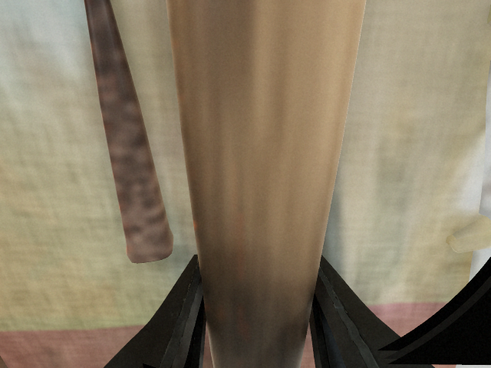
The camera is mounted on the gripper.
Operator: Sideways, where's the brown tapered stick at (125, 154) compared to the fingertips? Use centimeters. No need to be exact.
Robot: Left: 4 cm.
